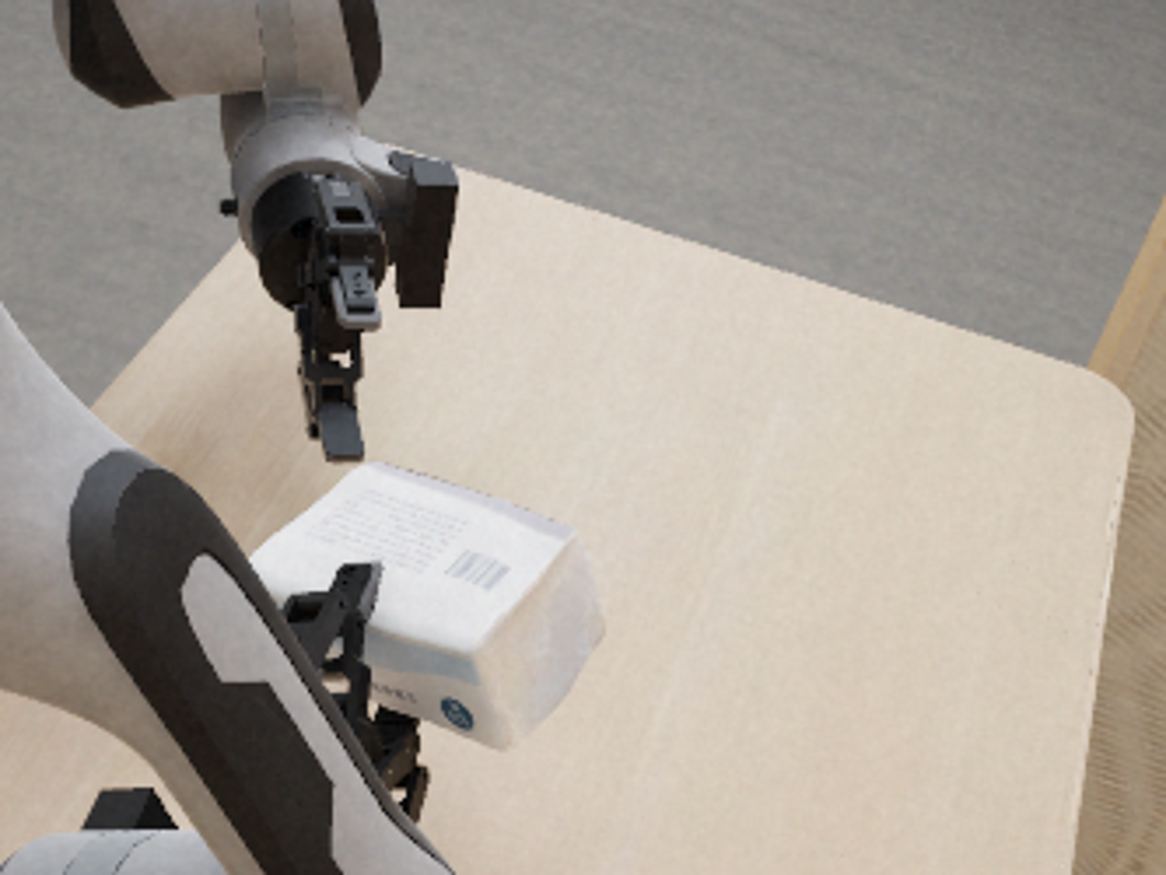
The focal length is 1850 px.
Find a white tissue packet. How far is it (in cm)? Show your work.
Position in the image: (526, 621)
Endpoints: (273, 535), (587, 659)
Size in pixels = √((587 − 273)² + (659 − 535)²) = 338 px
Physical size ≈ 16.9 cm
Depth = focal length × physical size ÷ size in pixels = 1850 × 16.9 ÷ 338 = 92.5 cm
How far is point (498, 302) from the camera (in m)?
1.41
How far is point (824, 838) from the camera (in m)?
1.09
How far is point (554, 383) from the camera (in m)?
1.35
